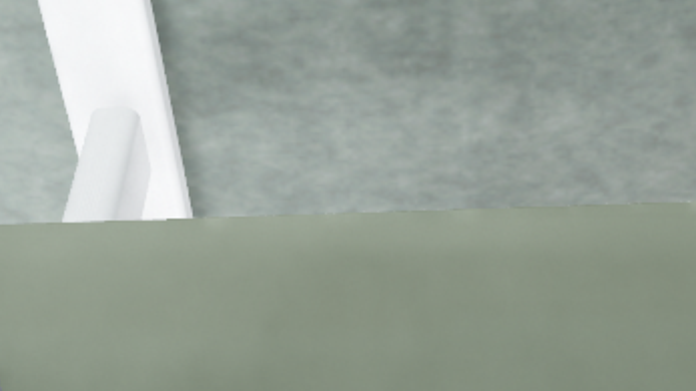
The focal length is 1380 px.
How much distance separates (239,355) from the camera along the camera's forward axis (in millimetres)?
162

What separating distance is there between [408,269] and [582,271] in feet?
0.070

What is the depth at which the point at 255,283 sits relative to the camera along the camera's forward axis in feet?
0.557

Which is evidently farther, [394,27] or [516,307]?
[394,27]

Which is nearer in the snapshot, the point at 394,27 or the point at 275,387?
the point at 275,387

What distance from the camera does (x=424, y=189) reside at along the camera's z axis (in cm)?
92.0

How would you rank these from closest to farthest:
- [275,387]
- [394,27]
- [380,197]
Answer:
[275,387]
[394,27]
[380,197]

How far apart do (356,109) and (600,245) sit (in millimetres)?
707

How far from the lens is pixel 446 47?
2.752 ft

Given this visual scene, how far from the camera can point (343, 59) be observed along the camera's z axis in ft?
2.781

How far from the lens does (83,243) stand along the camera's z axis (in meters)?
0.177

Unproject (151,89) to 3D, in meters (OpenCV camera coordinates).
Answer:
(-0.117, -0.063, 0.829)

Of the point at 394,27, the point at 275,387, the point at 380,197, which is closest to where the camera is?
the point at 275,387

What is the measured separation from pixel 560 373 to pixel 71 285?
0.199 ft

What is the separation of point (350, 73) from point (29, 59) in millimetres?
196

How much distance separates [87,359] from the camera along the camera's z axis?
163 mm

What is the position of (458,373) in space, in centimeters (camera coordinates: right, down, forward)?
(1.2, 2.0, 15.7)

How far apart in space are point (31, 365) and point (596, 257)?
68 millimetres

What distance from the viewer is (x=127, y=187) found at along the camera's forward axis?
0.806 meters

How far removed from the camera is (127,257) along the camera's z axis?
0.574 ft

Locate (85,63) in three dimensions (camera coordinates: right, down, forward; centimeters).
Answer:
(-15.4, -7.8, 81.7)
